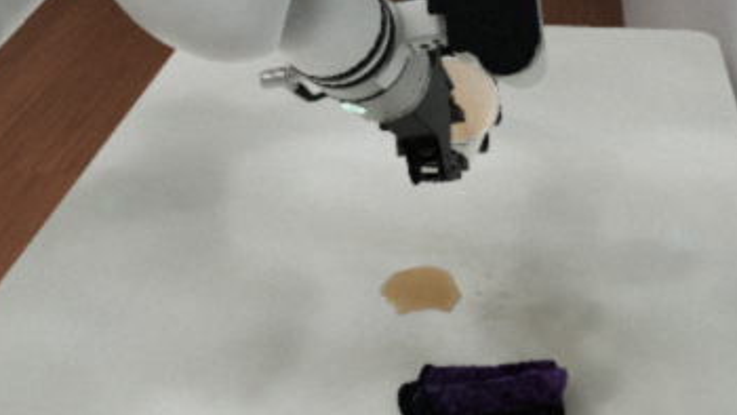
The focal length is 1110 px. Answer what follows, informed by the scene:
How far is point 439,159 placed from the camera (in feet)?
2.285

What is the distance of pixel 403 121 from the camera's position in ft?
2.164

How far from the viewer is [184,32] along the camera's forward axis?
0.444m

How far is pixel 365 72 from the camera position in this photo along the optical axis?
0.565 meters

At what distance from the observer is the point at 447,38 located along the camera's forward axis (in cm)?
55.7

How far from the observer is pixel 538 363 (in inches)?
33.65

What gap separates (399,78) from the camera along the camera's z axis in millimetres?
592

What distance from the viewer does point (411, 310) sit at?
958 mm
